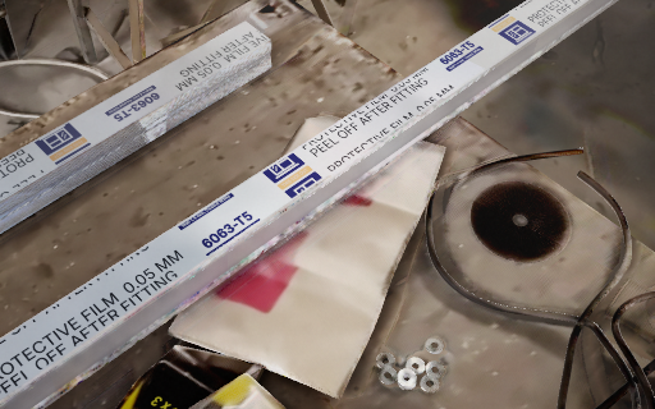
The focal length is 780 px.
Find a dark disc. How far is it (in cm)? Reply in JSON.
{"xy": [544, 220], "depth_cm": 81.1}
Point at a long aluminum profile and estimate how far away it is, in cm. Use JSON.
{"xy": [86, 341], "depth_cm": 63.1}
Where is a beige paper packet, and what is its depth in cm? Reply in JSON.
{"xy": [325, 304], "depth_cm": 73.2}
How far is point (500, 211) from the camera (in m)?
0.82
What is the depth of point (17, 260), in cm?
77.3
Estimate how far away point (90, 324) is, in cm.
64.2
